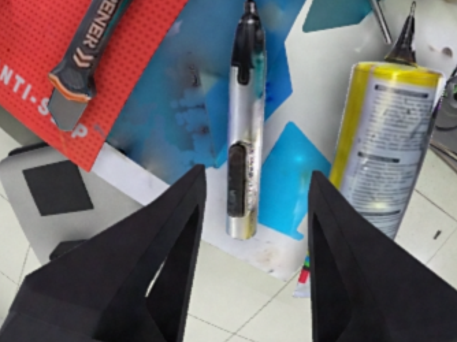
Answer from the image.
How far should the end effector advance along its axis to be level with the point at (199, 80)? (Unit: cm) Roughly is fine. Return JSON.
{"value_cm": 6}
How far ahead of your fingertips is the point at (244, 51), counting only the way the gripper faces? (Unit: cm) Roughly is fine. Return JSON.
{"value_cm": 5}
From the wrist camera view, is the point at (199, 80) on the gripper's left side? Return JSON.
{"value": true}
